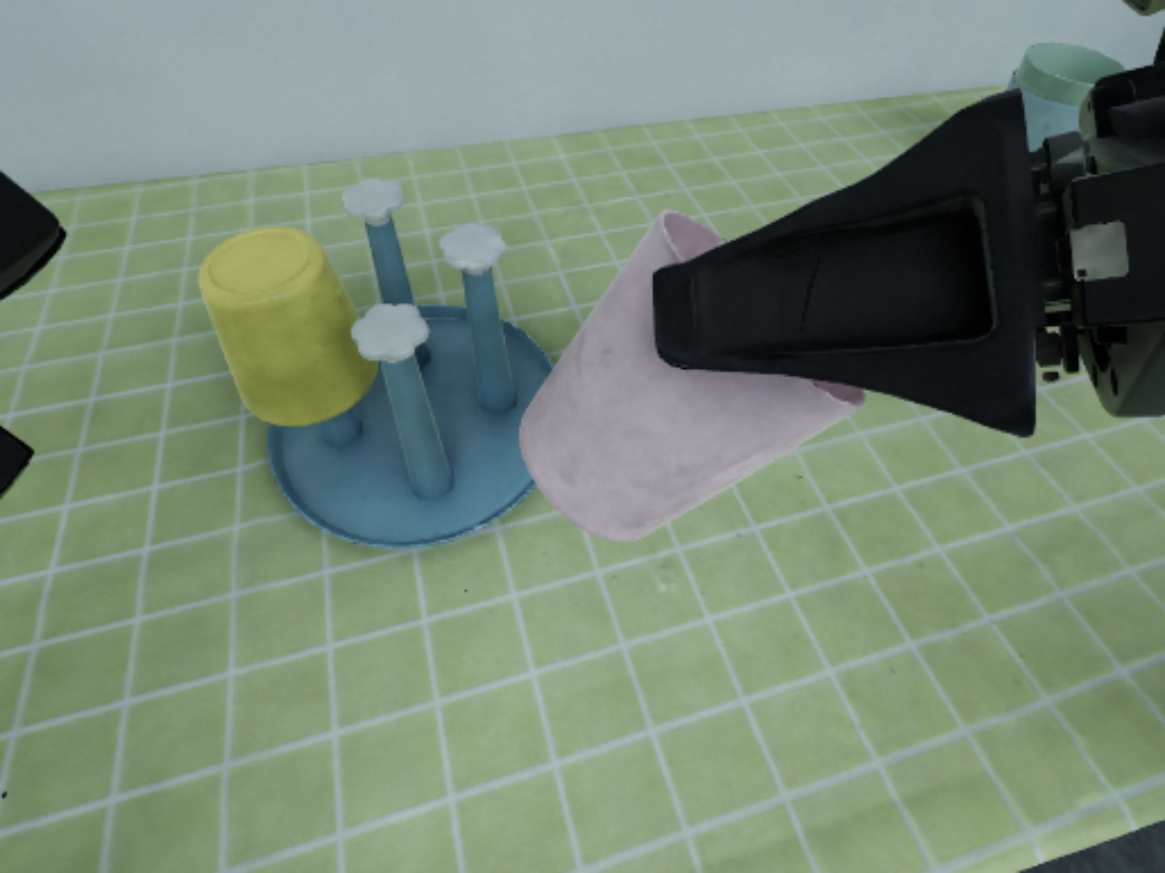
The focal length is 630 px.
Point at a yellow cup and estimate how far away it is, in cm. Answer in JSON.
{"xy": [282, 277], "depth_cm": 28.6}
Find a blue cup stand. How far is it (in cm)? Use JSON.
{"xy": [436, 377], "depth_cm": 42.1}
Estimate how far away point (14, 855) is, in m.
0.259
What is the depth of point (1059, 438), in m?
0.401
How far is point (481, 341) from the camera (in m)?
0.350
